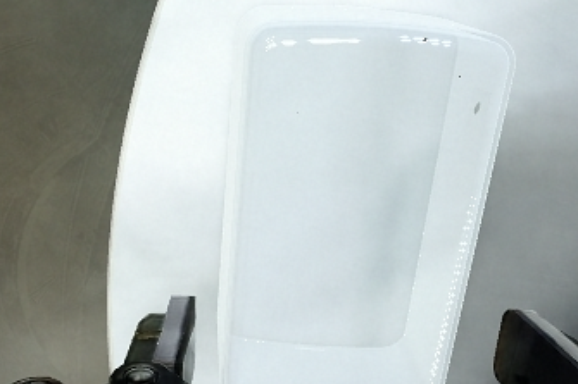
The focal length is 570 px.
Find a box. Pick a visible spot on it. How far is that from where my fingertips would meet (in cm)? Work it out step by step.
Where the fingertips would meet: at (339, 312), depth ≈ 16.9 cm
Box: at (375, 112), depth ≈ 16.3 cm
Forward = object depth − fingertip depth = 16.3 − 16.9 = -0.6 cm
Right of the fingertips ≈ 0.9 cm
Down from the fingertips ≈ -5.8 cm
Straight-line distance = √(forward² + right² + down²) = √((-0.6)² + 0.9² + (-5.8)²) = 5.9 cm
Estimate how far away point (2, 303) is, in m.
1.071
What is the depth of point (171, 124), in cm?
23.1
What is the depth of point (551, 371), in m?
0.132
